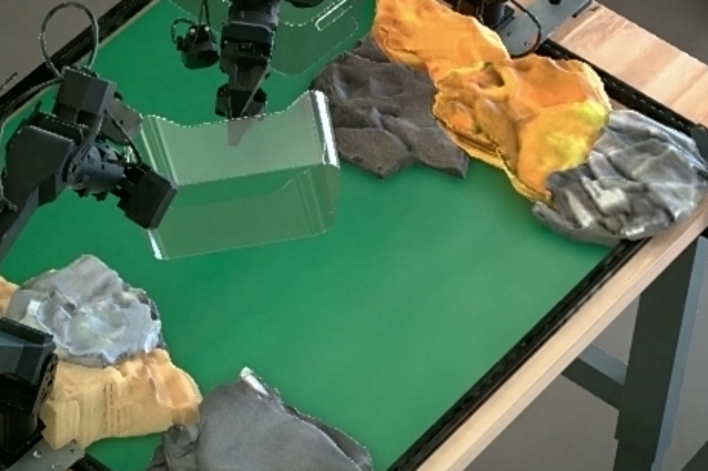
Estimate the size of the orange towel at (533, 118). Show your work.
Actual size ≈ 20.7 cm
Opposite edges: (451, 70), (591, 151)
Size in the image = √((591 - 451)² + (151 - 70)²) = 162 px
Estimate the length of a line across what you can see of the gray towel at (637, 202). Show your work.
Actual size ≈ 13.4 cm
Opposite edges: (589, 156), (667, 230)
Size in the image = √((667 - 589)² + (230 - 156)²) = 108 px
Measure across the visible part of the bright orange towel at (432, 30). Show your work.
Actual size ≈ 9.0 cm
Opposite edges: (406, 64), (450, 9)
Size in the image = √((450 - 406)² + (64 - 9)²) = 70 px
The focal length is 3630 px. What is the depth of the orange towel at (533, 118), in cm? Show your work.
Depth = focal length × actual size / size in the image = 3630 × 20.7 / 162 = 463.8 cm
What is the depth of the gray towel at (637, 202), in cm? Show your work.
Depth = focal length × actual size / size in the image = 3630 × 13.4 / 108 = 450.4 cm
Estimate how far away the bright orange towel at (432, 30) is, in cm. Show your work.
Depth = focal length × actual size / size in the image = 3630 × 9.0 / 70 = 466.7 cm
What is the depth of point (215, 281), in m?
4.42
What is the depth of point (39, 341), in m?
4.09
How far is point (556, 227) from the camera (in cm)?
449.3
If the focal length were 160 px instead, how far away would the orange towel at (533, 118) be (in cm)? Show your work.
Depth = focal length × actual size / size in the image = 160 × 20.7 / 162 = 20.4 cm
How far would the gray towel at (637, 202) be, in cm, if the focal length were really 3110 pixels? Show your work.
Depth = focal length × actual size / size in the image = 3110 × 13.4 / 108 = 385.9 cm
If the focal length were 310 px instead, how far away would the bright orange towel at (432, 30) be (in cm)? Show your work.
Depth = focal length × actual size / size in the image = 310 × 9.0 / 70 = 39.9 cm
